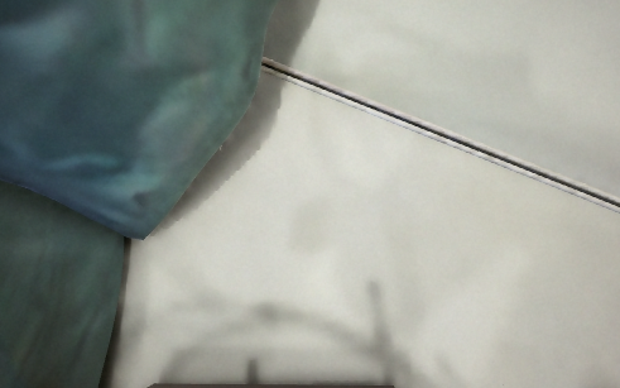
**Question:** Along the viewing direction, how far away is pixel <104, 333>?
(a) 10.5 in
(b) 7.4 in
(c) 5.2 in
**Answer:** b

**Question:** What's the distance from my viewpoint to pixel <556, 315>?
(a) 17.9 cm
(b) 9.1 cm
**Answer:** a

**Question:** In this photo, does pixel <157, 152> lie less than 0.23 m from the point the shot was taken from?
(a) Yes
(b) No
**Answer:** a

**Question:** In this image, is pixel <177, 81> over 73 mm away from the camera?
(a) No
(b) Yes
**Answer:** b

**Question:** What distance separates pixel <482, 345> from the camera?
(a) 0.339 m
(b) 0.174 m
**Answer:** b

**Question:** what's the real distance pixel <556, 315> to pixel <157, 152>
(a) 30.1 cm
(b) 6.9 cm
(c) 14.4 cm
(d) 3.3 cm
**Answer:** a

